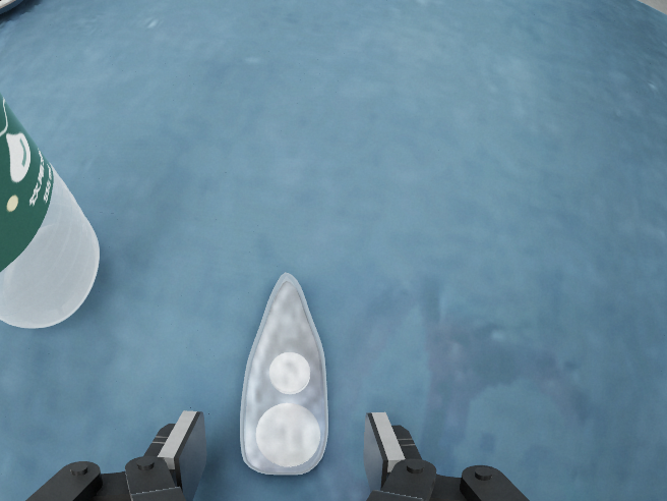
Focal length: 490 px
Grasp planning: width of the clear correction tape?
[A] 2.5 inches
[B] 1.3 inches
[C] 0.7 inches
B
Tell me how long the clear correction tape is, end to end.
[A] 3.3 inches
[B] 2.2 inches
A
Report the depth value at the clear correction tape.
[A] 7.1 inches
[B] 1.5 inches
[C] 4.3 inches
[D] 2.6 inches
A
